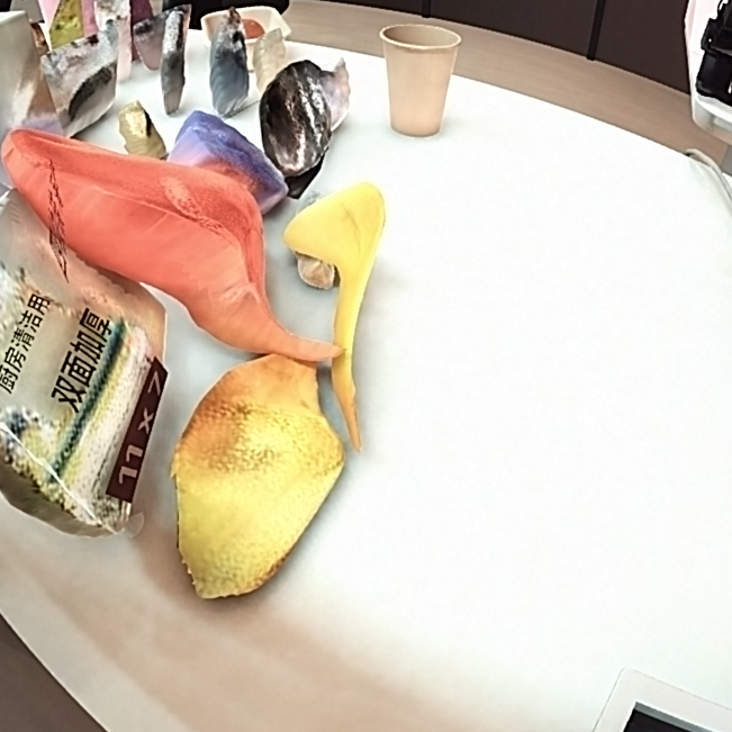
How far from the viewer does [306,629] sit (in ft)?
0.714

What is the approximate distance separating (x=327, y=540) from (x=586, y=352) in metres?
0.200

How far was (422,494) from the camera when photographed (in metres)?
0.262

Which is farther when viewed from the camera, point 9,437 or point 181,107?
point 181,107

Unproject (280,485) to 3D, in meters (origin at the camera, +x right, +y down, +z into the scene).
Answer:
(-0.038, 0.054, 0.232)

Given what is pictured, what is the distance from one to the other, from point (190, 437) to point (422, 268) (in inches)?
8.14

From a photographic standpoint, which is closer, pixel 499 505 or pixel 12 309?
pixel 12 309

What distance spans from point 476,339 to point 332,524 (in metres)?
0.148

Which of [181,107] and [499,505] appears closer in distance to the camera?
[499,505]

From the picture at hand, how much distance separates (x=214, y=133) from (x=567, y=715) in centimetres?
39.5

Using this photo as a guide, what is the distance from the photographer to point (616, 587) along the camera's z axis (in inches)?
9.08

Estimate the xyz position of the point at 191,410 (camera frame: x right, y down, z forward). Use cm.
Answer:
(-9.8, 2.7, 28.5)

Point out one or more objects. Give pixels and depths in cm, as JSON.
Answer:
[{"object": "paper cup", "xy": [416, 51], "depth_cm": 40.1}]

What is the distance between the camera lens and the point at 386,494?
26.1 centimetres

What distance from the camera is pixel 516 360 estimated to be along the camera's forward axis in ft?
1.039

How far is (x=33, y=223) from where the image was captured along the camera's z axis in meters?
0.189

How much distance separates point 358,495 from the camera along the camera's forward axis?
0.854ft

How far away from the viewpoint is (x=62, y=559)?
22.4 centimetres
